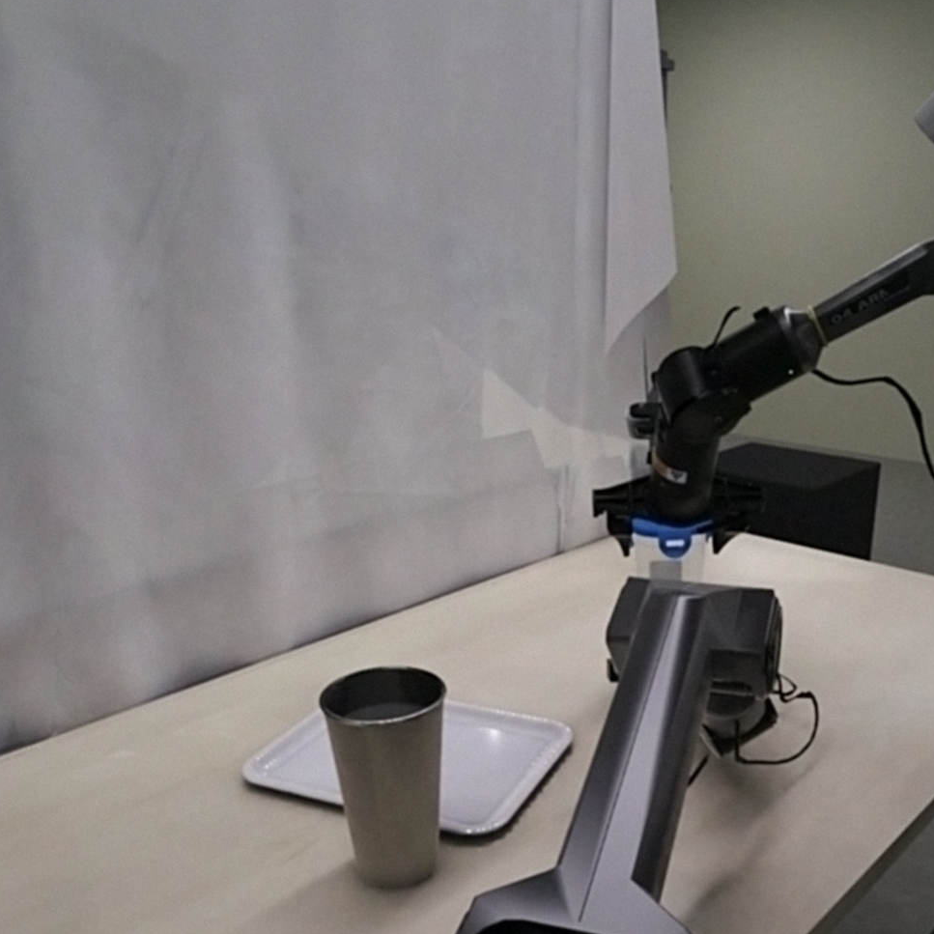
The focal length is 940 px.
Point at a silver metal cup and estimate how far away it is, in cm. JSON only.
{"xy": [405, 765], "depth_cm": 65.4}
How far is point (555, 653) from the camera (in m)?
1.084
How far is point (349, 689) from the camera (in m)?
0.701
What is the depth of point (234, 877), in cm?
70.8
